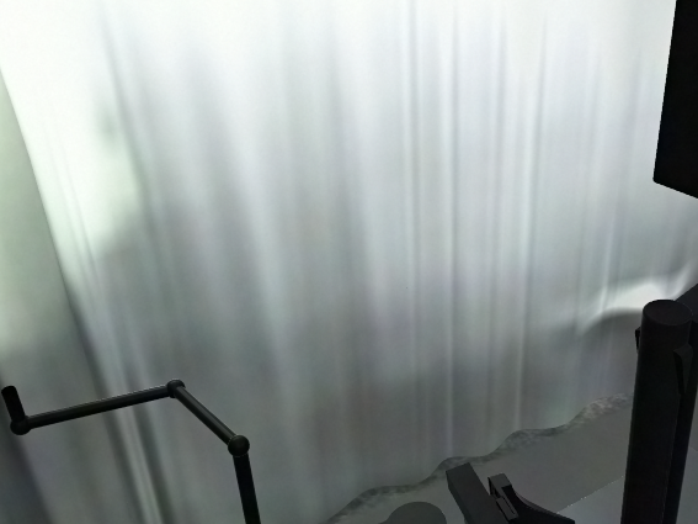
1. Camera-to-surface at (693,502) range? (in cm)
141.0
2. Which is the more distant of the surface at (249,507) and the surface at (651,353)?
surface at (249,507)
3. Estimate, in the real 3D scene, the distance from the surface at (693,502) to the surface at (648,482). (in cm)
118.3
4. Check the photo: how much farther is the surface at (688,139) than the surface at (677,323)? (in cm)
32.9
